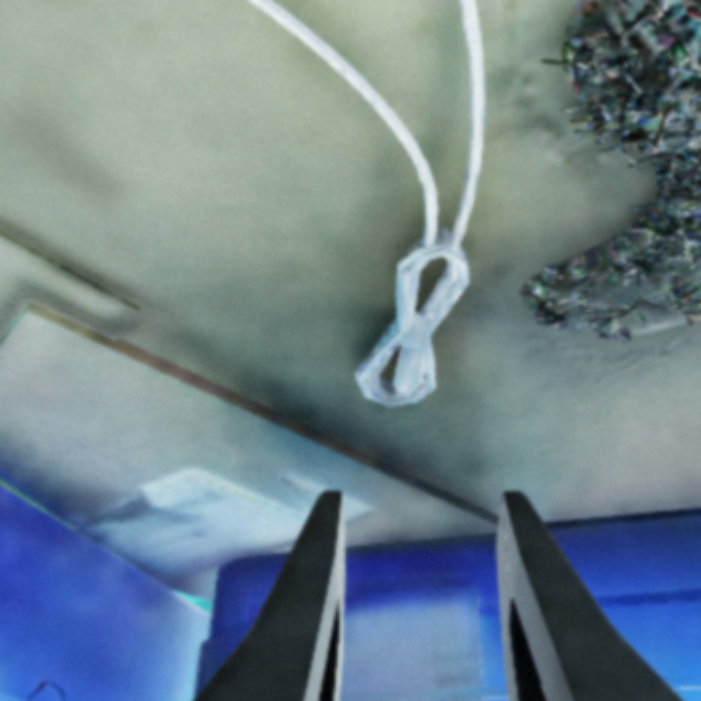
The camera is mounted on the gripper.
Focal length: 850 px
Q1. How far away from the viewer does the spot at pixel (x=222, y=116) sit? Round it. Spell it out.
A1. Five inches

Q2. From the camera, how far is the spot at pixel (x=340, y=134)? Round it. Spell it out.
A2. Five inches

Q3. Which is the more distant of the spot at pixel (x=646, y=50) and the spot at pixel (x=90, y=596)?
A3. The spot at pixel (x=90, y=596)

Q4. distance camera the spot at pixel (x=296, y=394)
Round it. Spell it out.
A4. Seven inches

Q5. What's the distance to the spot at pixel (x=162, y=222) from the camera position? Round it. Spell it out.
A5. Five inches

